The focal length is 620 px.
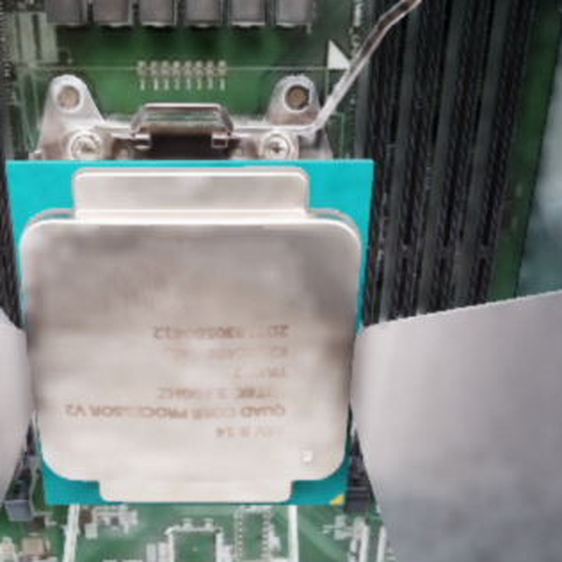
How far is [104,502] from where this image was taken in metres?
0.09

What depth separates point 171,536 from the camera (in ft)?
0.64

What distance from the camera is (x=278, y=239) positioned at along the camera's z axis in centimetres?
7.7

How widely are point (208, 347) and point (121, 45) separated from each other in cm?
9.6

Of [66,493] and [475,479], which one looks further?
[66,493]

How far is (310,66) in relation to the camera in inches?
6.02

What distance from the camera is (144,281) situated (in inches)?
3.02

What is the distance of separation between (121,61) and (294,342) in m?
0.10

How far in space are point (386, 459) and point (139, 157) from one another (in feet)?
0.34

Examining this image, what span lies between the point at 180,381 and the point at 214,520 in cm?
12.8

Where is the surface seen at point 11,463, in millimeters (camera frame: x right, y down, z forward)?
(-34, 23, 74)

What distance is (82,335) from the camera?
3.08 inches

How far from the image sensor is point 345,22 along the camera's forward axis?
15.1 centimetres

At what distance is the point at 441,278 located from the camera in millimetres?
170

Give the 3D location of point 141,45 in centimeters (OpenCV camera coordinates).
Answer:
(-3.4, -5.6, 14.6)

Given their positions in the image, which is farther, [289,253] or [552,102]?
[552,102]

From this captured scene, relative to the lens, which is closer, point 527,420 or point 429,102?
point 527,420
